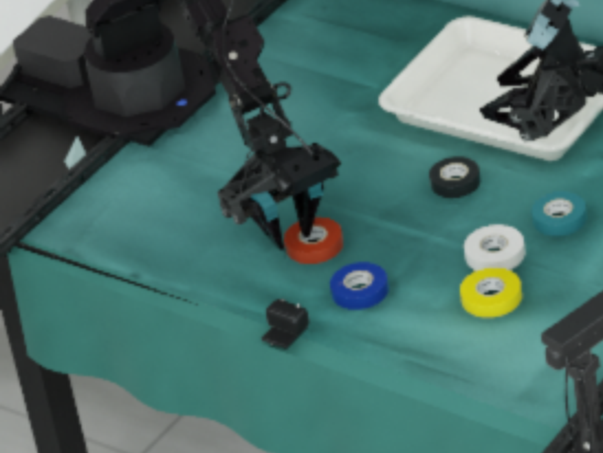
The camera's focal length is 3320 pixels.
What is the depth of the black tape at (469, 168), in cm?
438.2
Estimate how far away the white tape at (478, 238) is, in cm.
422.0
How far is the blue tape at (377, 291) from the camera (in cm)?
427.7
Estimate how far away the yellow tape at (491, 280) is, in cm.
419.1
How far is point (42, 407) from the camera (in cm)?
467.0
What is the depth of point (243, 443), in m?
5.120
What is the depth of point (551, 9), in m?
4.026
